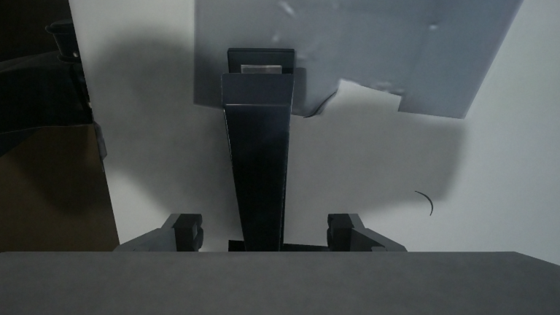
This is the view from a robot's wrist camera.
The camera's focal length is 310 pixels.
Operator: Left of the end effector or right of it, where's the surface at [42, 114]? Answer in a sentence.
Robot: The surface at [42, 114] is positioned to the gripper's left.
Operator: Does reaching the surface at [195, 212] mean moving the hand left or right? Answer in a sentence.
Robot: Relative to the gripper, the surface at [195, 212] is on the left.
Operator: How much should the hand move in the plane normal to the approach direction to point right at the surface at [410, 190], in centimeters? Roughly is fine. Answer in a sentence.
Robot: To center the surface at [410, 190] on the tool axis, the gripper moves 11 cm to the right and 2 cm down.
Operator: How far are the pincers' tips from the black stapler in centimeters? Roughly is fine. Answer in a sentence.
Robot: Measured from the fingertips, the black stapler is 4 cm away.
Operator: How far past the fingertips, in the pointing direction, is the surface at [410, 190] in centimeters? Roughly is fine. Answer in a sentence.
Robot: The approach depth from the fingertips to the surface at [410, 190] is about 9 cm.
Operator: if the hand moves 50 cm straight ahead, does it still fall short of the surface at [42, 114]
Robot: No.
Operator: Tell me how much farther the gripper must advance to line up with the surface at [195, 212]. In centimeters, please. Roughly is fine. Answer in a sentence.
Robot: The approach depth from the fingertips to the surface at [195, 212] is about 9 cm.
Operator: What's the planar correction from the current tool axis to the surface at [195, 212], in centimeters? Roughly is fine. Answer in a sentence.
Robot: In the gripper's own frame, pointing the fingers straight at the surface at [195, 212] calls for a shift of 6 cm to the left and 4 cm down.
